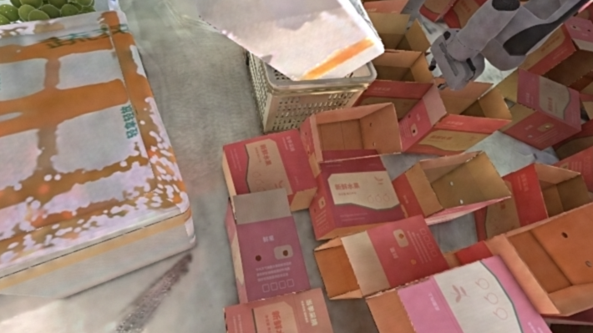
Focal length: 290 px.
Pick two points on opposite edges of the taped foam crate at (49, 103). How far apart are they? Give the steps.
Real span ≈ 74.7 cm
Edges: (29, 21), (69, 295)
Apparent span = sqrt((69 - 29)^2 + (295 - 21)^2) = 277 px
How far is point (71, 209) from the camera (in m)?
0.58
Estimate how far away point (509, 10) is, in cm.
76.9
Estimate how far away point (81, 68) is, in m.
0.74
